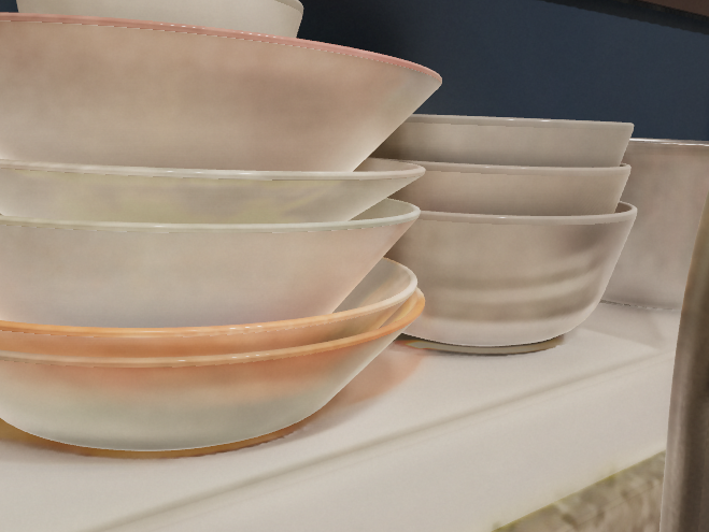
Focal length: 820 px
| proximity winner the surface at (x=72, y=92) vs the surface at (x=478, y=144) | The surface at (x=72, y=92). |
| lens-to-surface at (x=450, y=129) distance | 37 centimetres. |
| nearer of the surface at (x=702, y=430) and the surface at (x=344, y=348) | The surface at (x=702, y=430). |
| the surface at (x=565, y=225) z distance from camera | 37 centimetres. |
| the surface at (x=245, y=137) depth | 26 centimetres. |
